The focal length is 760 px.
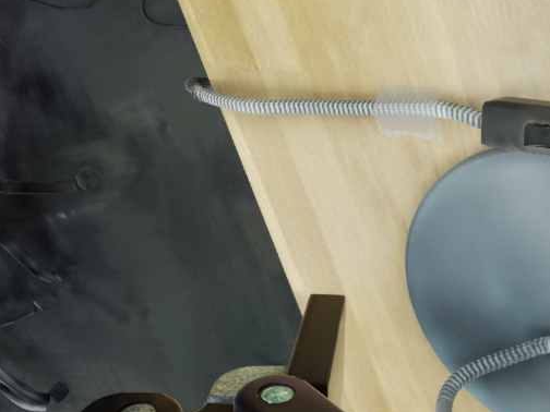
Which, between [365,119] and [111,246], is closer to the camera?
[365,119]

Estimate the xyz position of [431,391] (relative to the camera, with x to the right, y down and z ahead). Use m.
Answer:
(0.079, 0.094, 0.385)

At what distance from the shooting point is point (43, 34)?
66.39 inches

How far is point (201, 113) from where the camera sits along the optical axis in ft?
4.887

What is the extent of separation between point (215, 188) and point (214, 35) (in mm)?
1197

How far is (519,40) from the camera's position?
273 millimetres

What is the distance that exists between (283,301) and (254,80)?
4.105 feet

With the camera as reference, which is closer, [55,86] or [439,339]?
[439,339]

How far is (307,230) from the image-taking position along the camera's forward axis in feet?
1.275

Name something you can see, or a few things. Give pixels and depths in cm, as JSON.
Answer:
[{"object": "black cord switch", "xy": [535, 137], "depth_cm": 26.2}]

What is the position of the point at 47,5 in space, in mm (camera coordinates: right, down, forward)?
(-467, -415, 1619)

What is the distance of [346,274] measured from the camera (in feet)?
1.264

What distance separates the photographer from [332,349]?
0.132 meters

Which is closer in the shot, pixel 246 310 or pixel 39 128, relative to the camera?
pixel 246 310

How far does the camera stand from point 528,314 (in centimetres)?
31.2

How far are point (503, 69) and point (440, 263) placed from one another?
0.308 feet

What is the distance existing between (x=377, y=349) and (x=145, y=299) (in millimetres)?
1559

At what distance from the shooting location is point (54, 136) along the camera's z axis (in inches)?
72.27
